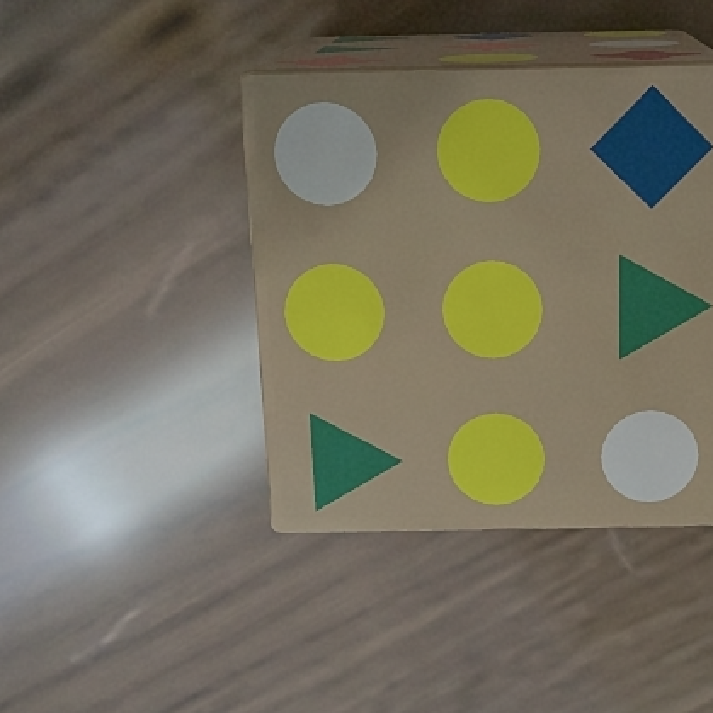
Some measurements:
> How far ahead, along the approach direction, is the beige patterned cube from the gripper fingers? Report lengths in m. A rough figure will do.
0.04 metres.
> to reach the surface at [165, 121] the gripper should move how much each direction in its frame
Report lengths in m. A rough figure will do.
Left: 0.05 metres, up: 0.03 metres and forward: 0.10 metres.
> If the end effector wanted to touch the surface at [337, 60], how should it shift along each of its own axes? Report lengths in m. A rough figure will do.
Left: 0.02 metres, up: 0.04 metres and forward: 0.05 metres.
